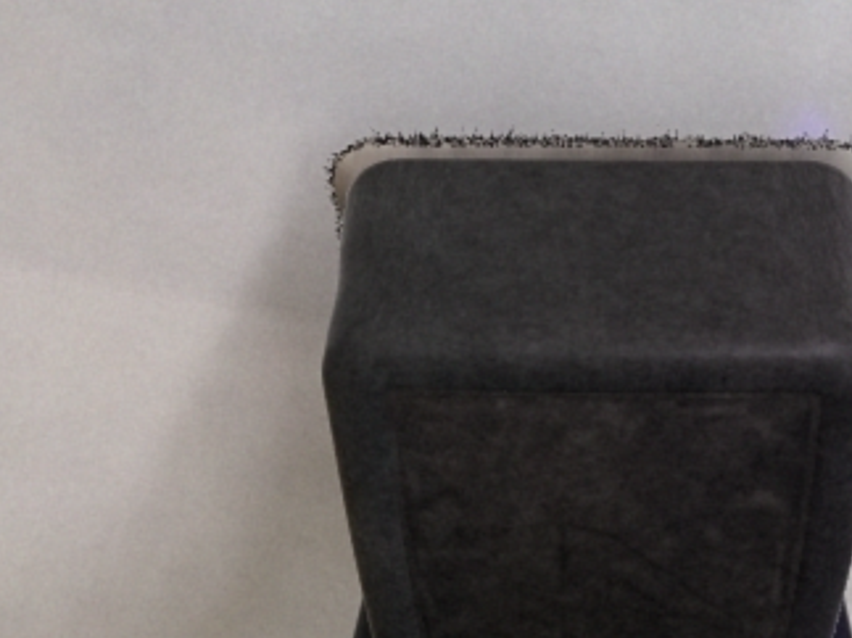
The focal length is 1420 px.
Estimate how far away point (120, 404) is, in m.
0.22
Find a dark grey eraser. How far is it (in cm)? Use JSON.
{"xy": [673, 394], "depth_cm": 12.0}
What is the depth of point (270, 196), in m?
0.20
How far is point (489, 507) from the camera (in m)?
0.13
